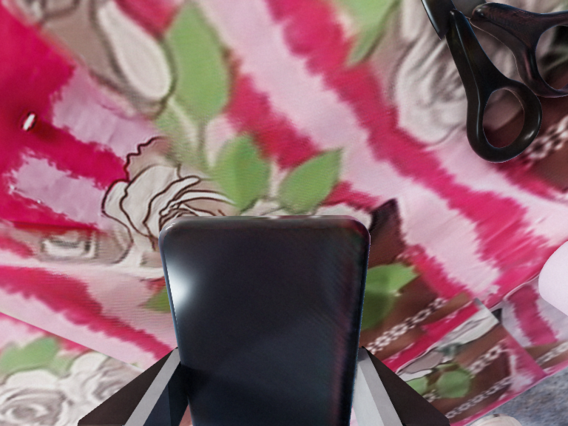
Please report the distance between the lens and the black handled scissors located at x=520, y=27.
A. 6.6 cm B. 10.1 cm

B

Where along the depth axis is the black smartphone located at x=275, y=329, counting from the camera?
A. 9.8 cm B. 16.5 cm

A

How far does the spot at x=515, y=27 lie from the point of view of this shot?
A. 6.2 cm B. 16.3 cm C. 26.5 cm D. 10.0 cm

D

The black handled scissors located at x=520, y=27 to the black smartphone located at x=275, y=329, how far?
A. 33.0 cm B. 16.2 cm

B

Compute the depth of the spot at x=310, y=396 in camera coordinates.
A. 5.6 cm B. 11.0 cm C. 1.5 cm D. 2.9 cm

B

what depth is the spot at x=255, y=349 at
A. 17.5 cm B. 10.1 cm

B

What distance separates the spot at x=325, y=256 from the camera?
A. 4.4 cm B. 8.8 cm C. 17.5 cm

B

